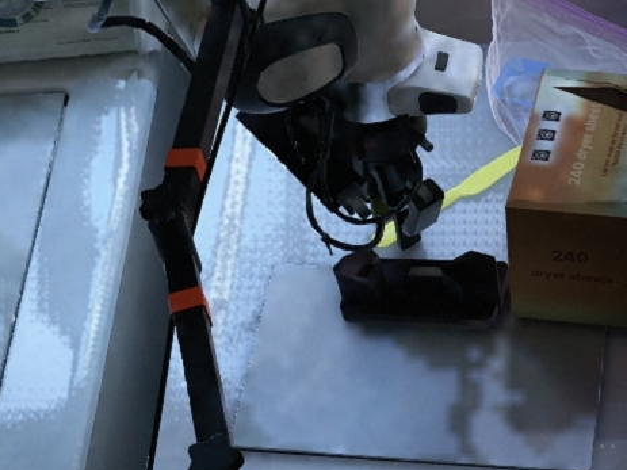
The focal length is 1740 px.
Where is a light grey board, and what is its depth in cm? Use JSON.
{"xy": [489, 405], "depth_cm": 142.0}
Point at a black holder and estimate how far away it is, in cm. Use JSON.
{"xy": [461, 293], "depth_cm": 145.7}
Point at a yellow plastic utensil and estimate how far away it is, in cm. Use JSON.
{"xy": [485, 175], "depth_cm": 158.0}
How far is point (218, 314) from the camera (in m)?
1.55
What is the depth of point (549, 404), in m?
1.41
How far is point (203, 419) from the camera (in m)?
1.00
